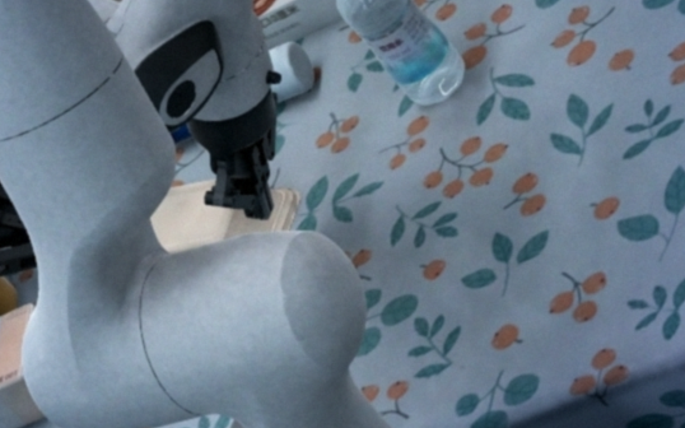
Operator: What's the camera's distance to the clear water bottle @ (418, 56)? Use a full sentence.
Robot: Looking through the camera, the clear water bottle @ (418, 56) is about 2.59 m away.
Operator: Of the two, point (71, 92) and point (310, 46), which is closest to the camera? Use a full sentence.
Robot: Of the two, point (71, 92) and point (310, 46), the one nearest the camera is point (71, 92).
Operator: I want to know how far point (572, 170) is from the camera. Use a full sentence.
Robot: The estimated depth of point (572, 170) from the camera is 2.47 m.
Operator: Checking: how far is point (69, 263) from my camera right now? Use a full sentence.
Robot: Point (69, 263) appears at a camera distance of 1.94 m.
